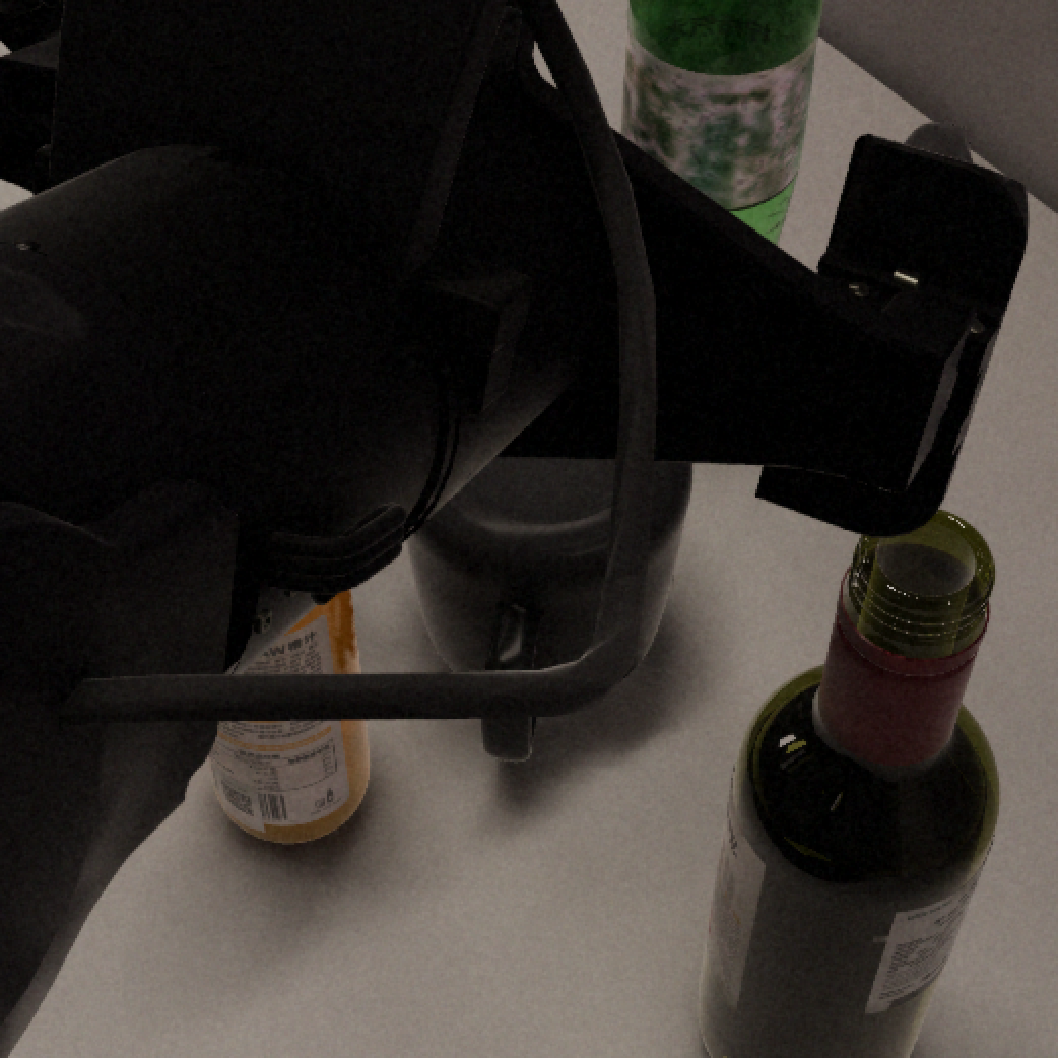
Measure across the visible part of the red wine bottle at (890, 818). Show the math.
True size ≈ 6.0 cm
Opposite edges: (729, 791), (992, 836)
Size in the image = sqrt((992 - 729)^2 + (836 - 791)^2) = 267 px
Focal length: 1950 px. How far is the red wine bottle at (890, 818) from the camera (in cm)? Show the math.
Depth = focal length * true size / size in the image = 1950 * 6.0 / 267 = 43.8 cm
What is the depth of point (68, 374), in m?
0.177
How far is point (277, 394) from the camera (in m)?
0.195
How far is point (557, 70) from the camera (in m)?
0.216
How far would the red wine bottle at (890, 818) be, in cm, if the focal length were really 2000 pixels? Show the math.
Depth = focal length * true size / size in the image = 2000 * 6.0 / 267 = 44.9 cm
